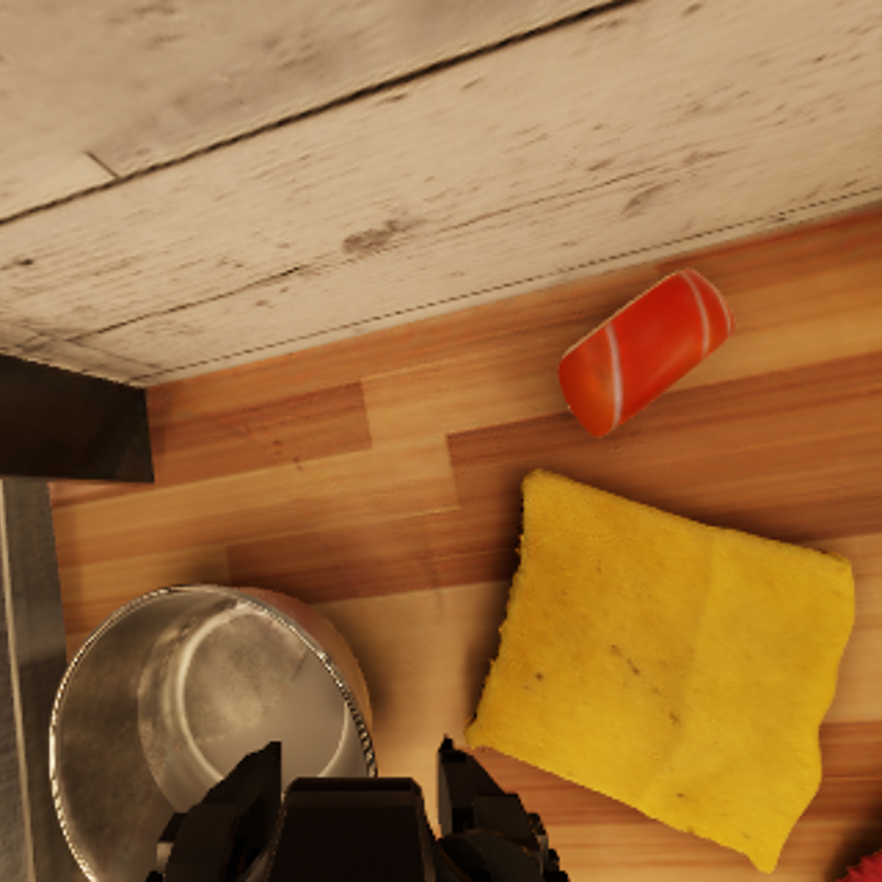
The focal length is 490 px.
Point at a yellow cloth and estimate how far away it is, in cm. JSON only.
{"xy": [671, 701], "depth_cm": 16.0}
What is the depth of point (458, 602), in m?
0.19
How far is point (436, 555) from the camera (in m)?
0.19
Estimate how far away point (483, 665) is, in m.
0.19
